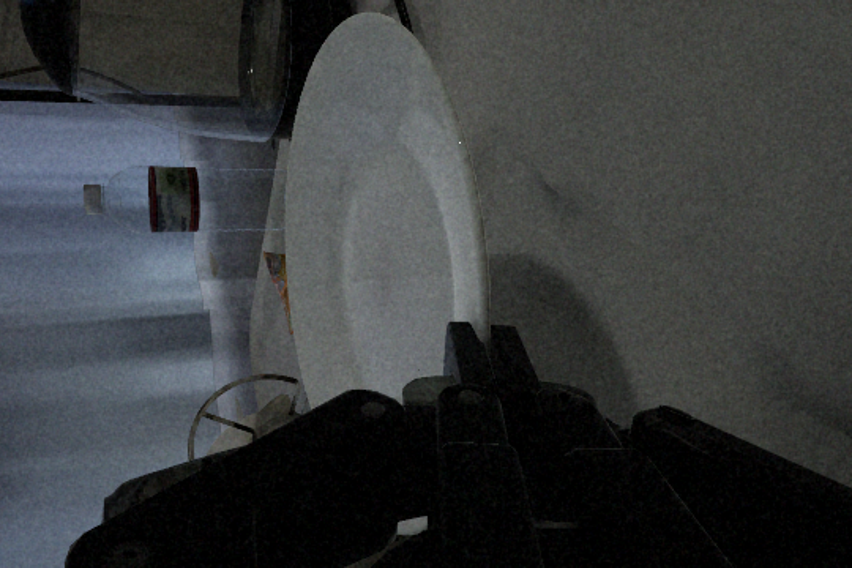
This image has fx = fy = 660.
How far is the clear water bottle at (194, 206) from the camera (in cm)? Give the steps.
Actual size ≈ 6.2 cm
Edge pixels: (194, 167), (194, 231)
Size in the image = 231 − 167 = 64 px
Depth = focal length × actual size ÷ size in the image = 660 × 6.2 ÷ 64 = 63.9 cm
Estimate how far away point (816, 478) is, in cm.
10.4
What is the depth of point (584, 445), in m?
0.107
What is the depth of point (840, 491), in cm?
10.1
